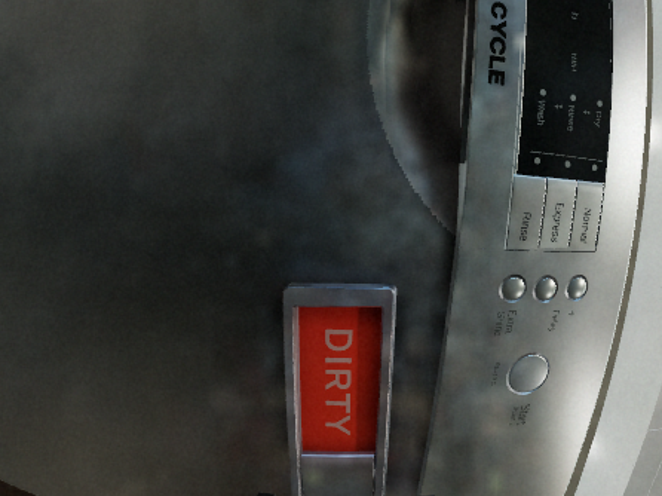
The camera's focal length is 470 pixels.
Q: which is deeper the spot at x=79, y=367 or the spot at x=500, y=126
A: the spot at x=79, y=367
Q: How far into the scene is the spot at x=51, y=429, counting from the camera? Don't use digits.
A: two hundred forty-four millimetres
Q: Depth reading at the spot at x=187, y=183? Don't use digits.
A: two hundred one millimetres
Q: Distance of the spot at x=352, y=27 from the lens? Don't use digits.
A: one hundred eighty millimetres
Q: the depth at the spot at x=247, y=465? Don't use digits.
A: two hundred thirty-five millimetres
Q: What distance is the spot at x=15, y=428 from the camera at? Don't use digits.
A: two hundred forty-eight millimetres
